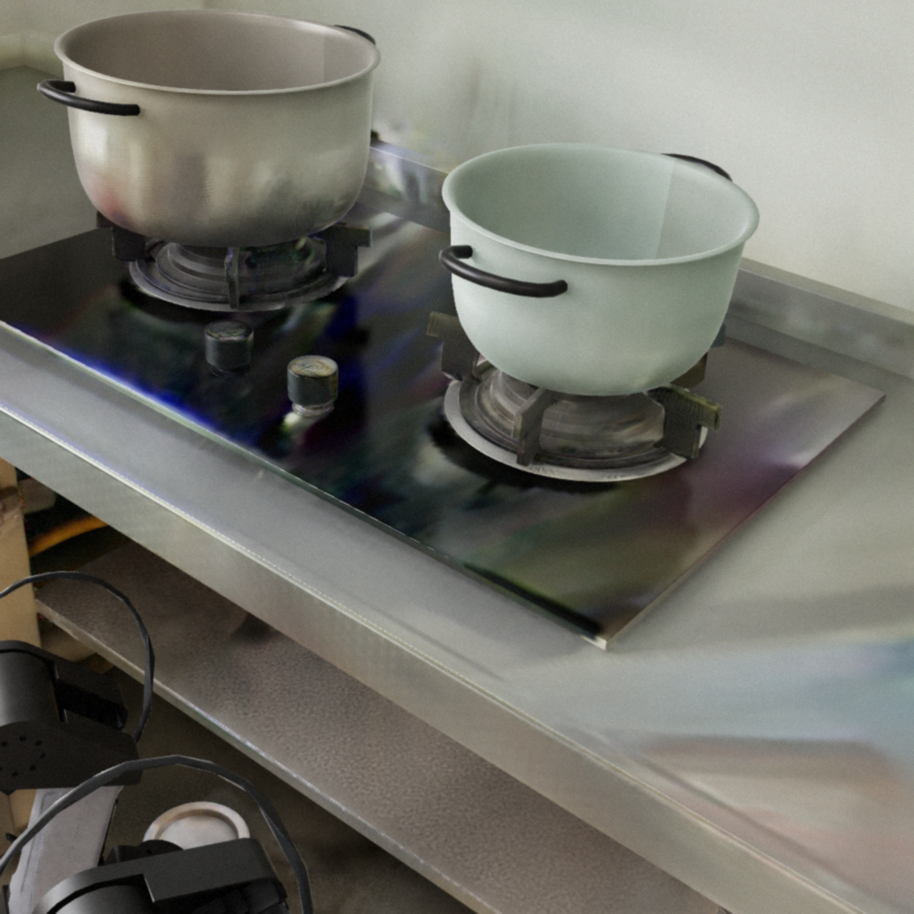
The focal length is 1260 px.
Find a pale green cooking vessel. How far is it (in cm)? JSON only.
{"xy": [559, 225], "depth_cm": 104.7}
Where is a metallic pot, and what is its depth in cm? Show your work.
Pixel: (147, 88)
Opposite edges: (67, 111), (369, 144)
Size in pixels = sqrt((369 - 67)**2 + (144 - 111)**2) = 304 px
True size ~ 25.7 cm
Depth = focal length * true size / size in pixels = 1260 * 25.7 / 304 = 106.5 cm
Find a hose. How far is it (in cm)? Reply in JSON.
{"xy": [41, 542], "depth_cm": 137.4}
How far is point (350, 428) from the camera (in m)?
0.979
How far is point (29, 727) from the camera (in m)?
0.867
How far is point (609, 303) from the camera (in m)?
0.854
